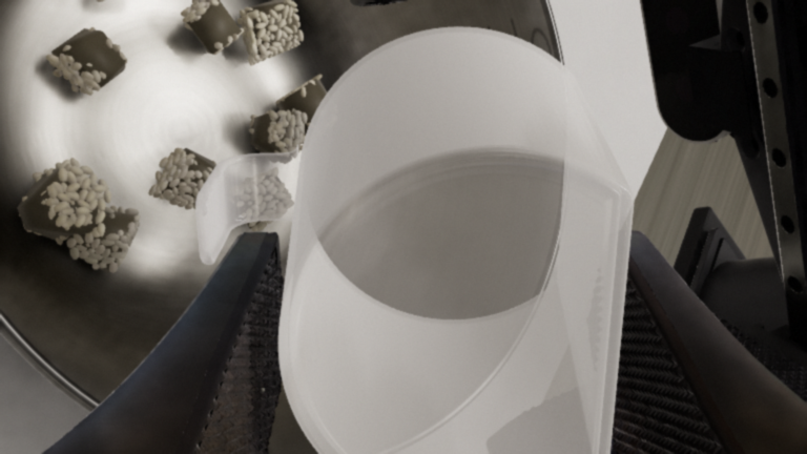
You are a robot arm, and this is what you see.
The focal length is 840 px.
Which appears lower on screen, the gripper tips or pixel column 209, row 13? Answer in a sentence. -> In the picture, the gripper tips appear lower than pixel column 209, row 13.
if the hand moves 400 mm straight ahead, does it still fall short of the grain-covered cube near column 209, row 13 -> No
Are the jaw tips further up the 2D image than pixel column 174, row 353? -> Yes.
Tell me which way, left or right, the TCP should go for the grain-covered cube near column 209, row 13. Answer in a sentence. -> To reach the grain-covered cube near column 209, row 13, the hand has to go left.
